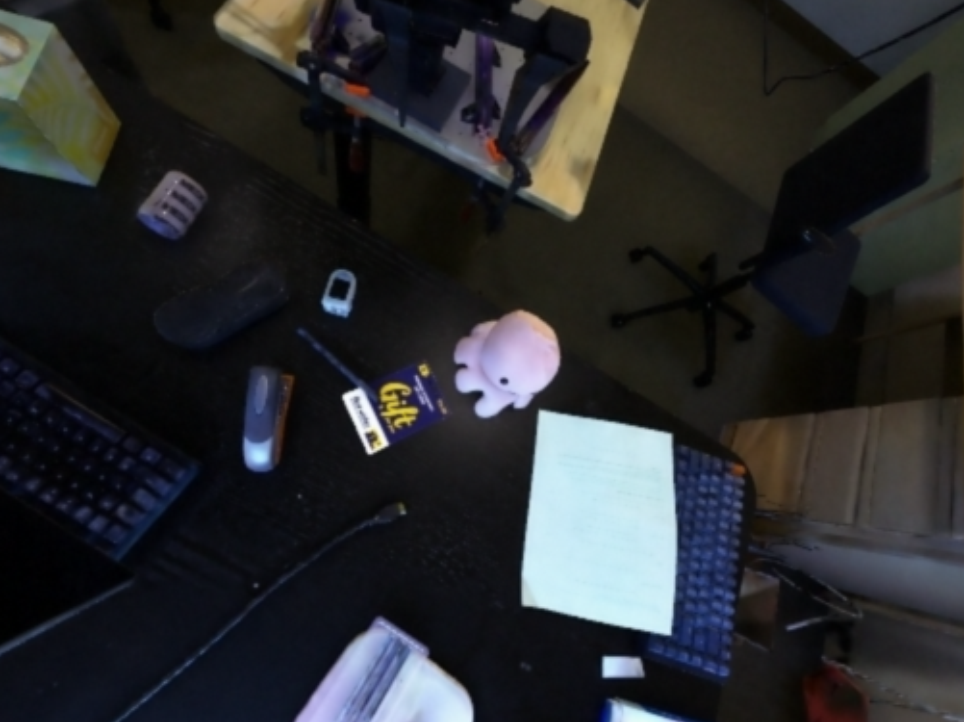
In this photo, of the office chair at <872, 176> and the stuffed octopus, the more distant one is the office chair.
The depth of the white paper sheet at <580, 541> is 54 cm.
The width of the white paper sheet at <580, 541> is 23 cm.
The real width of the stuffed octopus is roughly 16 cm.
